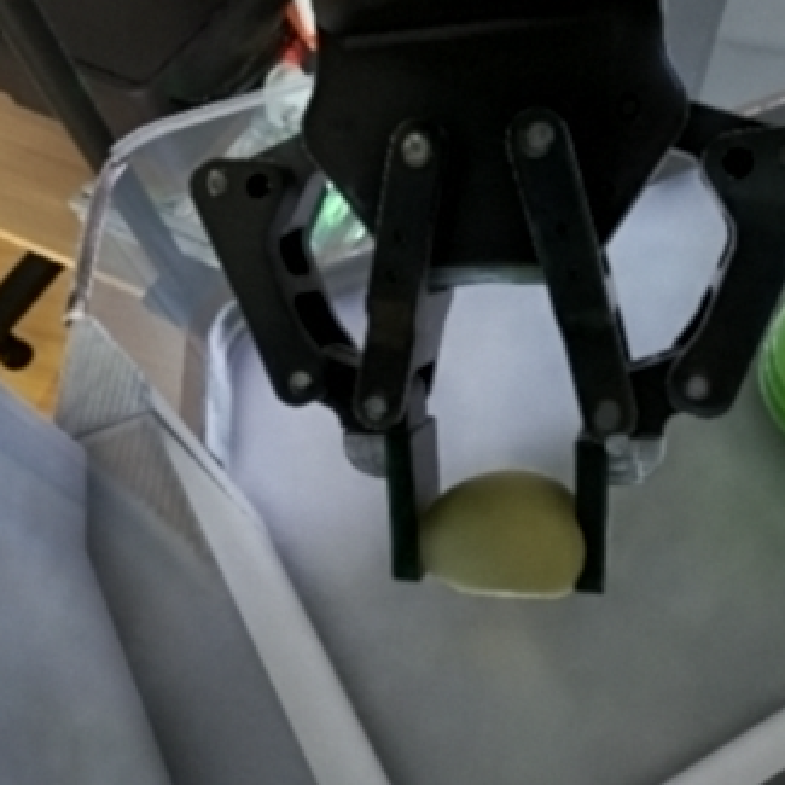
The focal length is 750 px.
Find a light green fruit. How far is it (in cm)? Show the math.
Position in the image: (479, 515)
Edge pixels: (420, 533), (581, 533)
Span in the image = 581 − 420 = 161 px
Real span ≈ 3.8 cm
Distance from the camera = focal length × real span ÷ span in the image = 750 × 3.8 ÷ 161 = 17.7 cm
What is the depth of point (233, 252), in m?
0.17
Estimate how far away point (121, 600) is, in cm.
14.8
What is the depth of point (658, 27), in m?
0.14
